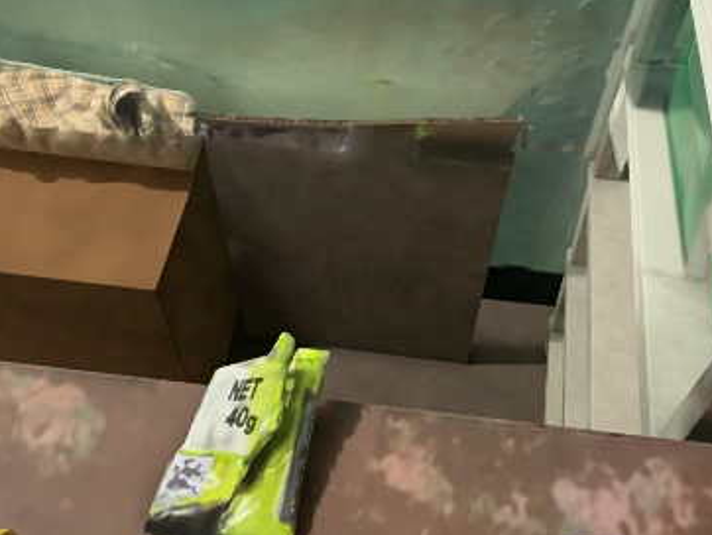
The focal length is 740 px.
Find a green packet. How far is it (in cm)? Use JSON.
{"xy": [193, 516], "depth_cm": 31.1}
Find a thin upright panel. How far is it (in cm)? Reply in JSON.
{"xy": [309, 262], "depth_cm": 96.4}
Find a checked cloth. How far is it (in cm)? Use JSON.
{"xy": [166, 132], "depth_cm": 79.5}
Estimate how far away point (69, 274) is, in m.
0.80
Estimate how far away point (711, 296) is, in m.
0.50
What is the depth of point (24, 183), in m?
0.89
